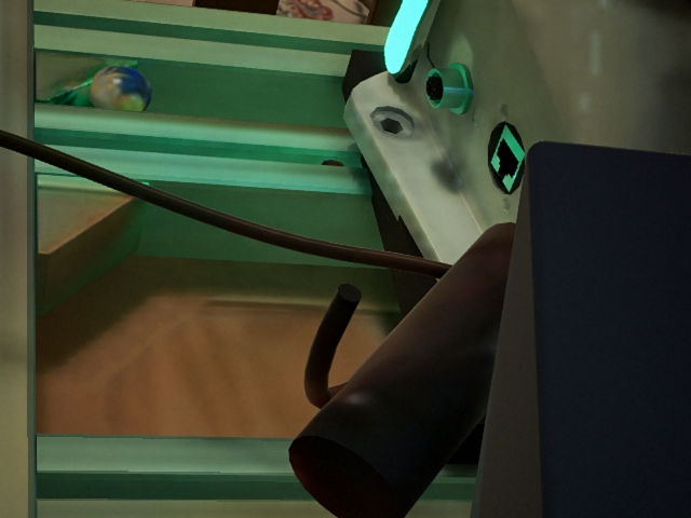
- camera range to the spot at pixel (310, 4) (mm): 714
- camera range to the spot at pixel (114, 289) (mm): 488
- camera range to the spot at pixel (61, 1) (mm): 536
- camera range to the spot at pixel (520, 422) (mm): 199
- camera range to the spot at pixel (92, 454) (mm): 391
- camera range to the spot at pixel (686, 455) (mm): 178
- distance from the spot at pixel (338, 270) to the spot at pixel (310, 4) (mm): 235
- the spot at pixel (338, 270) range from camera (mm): 521
